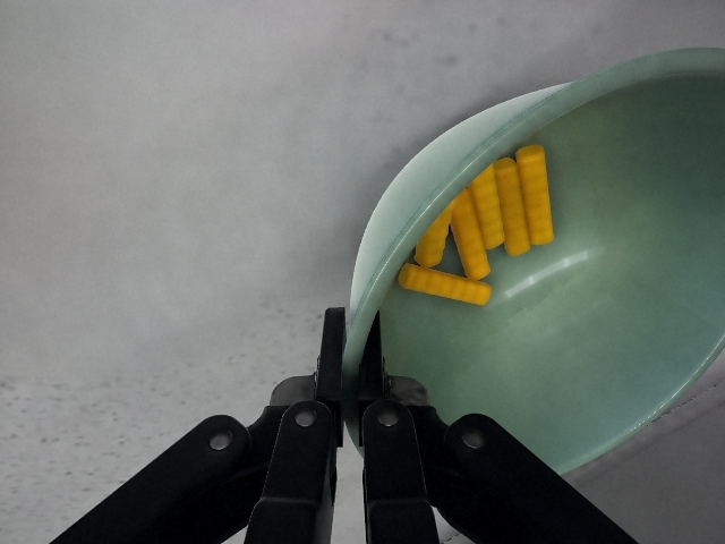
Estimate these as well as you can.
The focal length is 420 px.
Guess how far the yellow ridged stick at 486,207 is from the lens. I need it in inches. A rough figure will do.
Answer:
7 inches
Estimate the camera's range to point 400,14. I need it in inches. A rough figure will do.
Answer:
6 inches
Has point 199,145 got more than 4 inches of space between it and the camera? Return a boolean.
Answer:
true
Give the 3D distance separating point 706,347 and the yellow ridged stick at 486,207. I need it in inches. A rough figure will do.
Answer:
4 inches
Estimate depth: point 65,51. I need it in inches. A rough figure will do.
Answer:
5 inches
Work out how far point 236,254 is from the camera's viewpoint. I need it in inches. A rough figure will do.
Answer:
8 inches
